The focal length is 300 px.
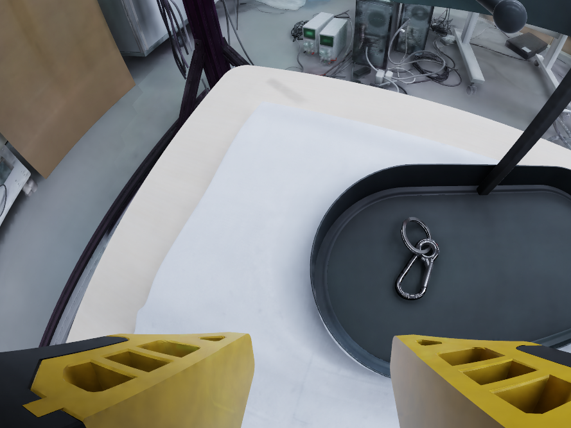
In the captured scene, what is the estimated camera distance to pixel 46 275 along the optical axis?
962 millimetres

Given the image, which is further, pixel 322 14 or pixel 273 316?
pixel 322 14

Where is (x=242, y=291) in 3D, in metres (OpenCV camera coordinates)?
(-0.032, 0.056, 0.212)

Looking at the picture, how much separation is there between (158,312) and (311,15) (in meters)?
1.93

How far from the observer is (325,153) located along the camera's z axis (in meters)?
0.26

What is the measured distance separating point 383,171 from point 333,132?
83 millimetres

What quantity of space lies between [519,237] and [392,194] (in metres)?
0.12

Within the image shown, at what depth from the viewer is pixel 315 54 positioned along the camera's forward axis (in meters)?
1.36

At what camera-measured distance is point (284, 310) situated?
0.661 ft

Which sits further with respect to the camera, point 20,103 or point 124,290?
point 20,103

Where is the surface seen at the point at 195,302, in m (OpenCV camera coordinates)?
(-0.069, 0.066, 0.212)

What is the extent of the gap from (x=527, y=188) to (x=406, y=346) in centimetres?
25.3

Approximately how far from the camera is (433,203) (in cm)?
21.7

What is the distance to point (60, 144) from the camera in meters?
1.21

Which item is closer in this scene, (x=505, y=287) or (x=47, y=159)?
(x=505, y=287)

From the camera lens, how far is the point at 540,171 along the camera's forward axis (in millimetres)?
191

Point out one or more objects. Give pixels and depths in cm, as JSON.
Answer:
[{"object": "black oval tray", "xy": [558, 270], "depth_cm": 17.1}]

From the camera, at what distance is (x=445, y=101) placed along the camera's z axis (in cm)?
111.5
